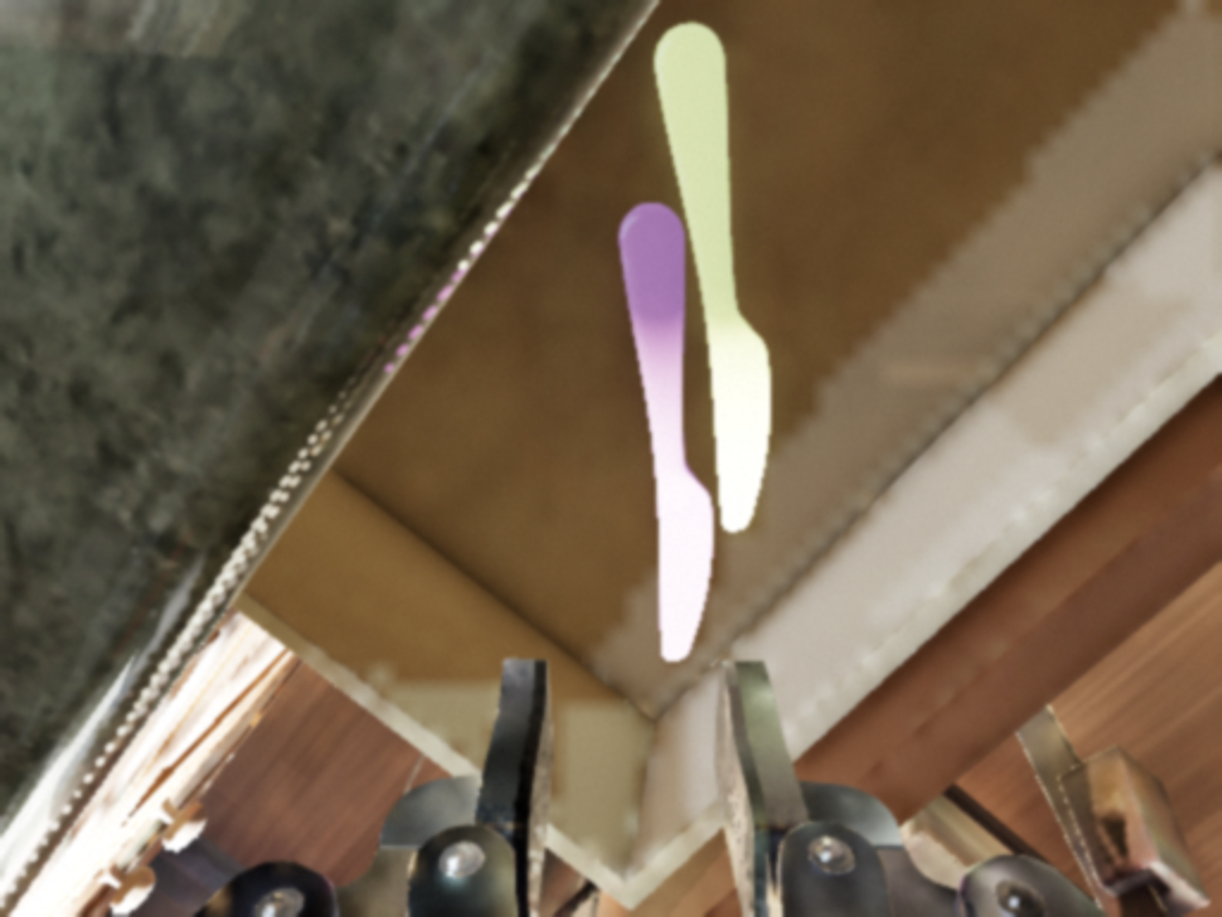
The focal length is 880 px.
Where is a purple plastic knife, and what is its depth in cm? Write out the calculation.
Location: (662, 314)
Edge pixels: (648, 203), (693, 639)
Size in the image = sqrt((693 - 648)**2 + (639 - 203)**2) = 438 px
True size ~ 16.5 cm
Depth = focal length * true size / size in the image = 880 * 16.5 / 438 = 33.2 cm
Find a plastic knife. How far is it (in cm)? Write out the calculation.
Location: (741, 383)
Edge pixels: (683, 24), (754, 503)
Size in the image = sqrt((754 - 683)**2 + (503 - 24)**2) = 484 px
True size ~ 16.4 cm
Depth = focal length * true size / size in the image = 880 * 16.4 / 484 = 29.8 cm
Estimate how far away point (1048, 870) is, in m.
0.10
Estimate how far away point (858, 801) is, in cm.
11.6
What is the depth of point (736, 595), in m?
0.34
